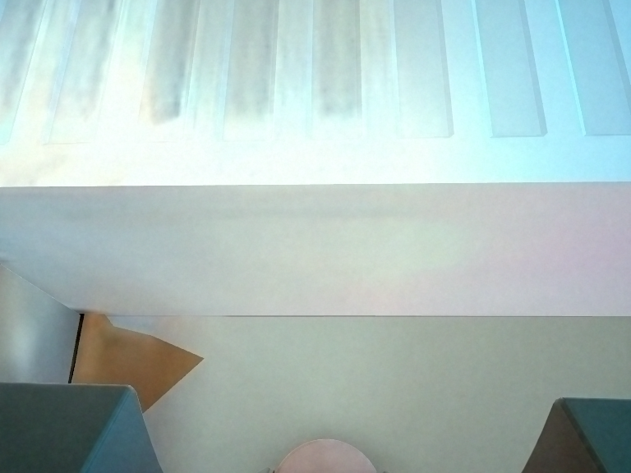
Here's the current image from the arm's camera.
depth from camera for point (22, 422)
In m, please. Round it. 0.04 m.
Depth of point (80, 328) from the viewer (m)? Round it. 0.19 m.
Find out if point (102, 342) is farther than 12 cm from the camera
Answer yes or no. Yes.
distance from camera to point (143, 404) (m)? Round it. 0.18 m.
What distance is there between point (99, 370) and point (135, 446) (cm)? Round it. 15 cm.
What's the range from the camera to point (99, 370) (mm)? 188 mm.
